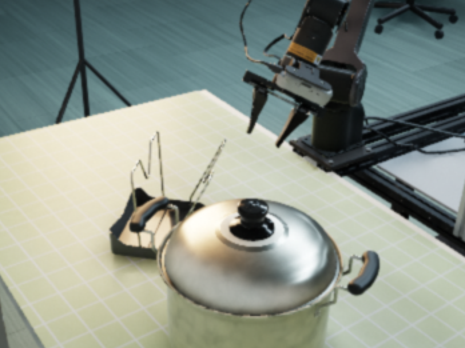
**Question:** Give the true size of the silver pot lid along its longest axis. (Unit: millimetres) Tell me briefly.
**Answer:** I make the silver pot lid about 208 millimetres.

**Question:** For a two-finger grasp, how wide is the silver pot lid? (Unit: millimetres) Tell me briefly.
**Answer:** It measures about 139 millimetres.

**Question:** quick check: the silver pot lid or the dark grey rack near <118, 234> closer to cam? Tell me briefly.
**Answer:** The silver pot lid is in front.

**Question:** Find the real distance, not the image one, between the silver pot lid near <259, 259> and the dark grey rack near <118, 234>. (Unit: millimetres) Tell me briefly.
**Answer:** roughly 366 millimetres

